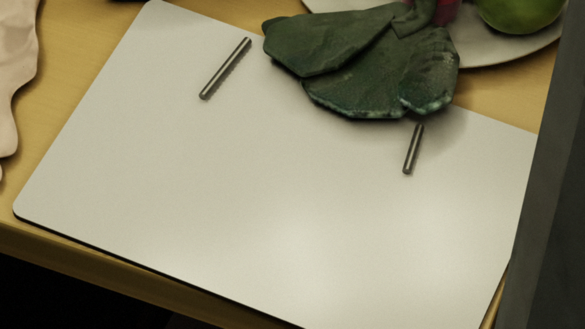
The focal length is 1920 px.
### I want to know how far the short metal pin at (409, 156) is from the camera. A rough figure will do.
The camera is 4 feet from the short metal pin at (409, 156).

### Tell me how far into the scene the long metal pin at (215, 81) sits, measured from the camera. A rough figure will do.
Depth: 4 feet.

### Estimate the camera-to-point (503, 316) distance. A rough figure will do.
About 4 feet from the camera.

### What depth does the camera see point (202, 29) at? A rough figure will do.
Estimated at 4 feet.

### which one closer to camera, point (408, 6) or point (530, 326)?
That would be point (530, 326).

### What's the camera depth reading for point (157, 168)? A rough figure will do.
That's 4 feet.

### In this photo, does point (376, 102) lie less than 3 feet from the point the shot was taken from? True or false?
False

